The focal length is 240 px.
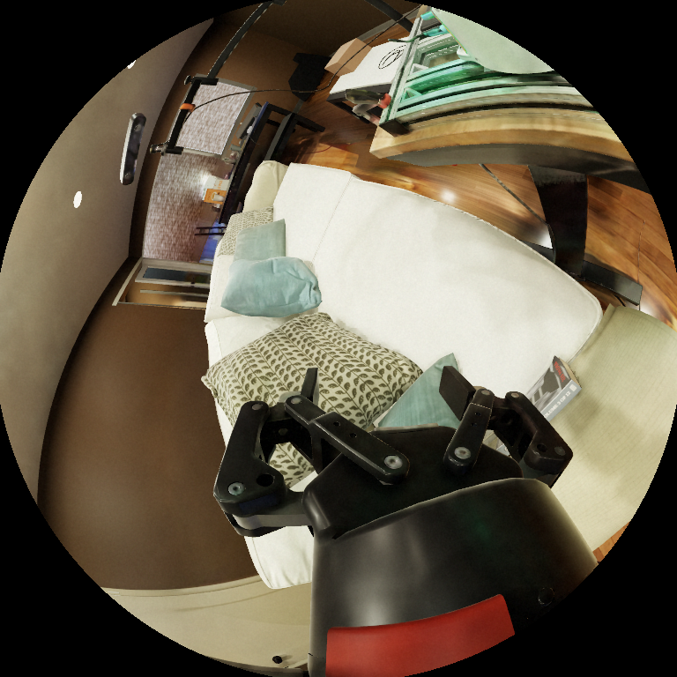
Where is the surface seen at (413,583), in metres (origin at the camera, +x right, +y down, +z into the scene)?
(0.012, 0.039, 0.022)

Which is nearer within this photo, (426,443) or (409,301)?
(426,443)

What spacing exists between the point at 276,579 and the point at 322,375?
20.32 inches

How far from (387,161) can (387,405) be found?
1548mm

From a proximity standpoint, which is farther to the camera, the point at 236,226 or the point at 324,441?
the point at 236,226

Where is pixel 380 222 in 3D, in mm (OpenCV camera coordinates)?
(123, -341, 636)

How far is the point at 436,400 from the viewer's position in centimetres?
38.3

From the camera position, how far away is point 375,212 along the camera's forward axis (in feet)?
2.14

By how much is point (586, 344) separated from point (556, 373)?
0.09 m

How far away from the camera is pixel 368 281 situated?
686mm

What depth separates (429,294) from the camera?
0.51m

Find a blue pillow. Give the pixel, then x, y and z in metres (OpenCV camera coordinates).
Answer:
[247,287], at (-0.359, -0.200, 0.874)

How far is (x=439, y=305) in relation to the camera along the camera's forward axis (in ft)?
1.62

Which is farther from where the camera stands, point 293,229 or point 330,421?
point 293,229

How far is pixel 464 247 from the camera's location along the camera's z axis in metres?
0.44

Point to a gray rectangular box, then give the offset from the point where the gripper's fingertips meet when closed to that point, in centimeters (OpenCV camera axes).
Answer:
(556, 397), offset (28.5, 6.0, 6.3)

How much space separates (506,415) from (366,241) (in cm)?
67.4

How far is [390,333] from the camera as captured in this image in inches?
24.54

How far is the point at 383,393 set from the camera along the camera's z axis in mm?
497
